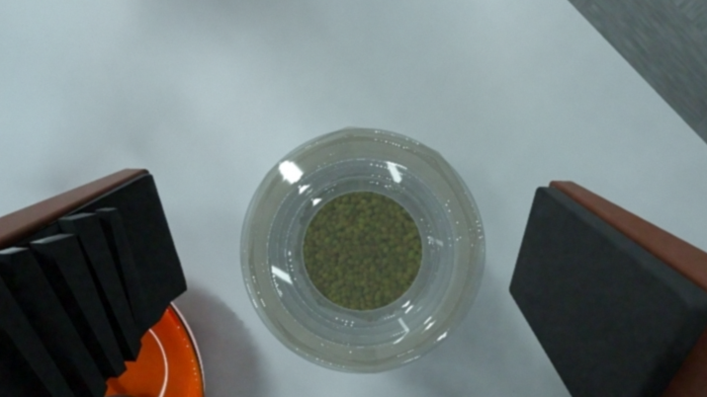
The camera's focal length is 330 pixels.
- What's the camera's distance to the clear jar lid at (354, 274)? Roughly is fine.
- about 10 cm
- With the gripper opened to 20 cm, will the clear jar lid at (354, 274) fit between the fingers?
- yes
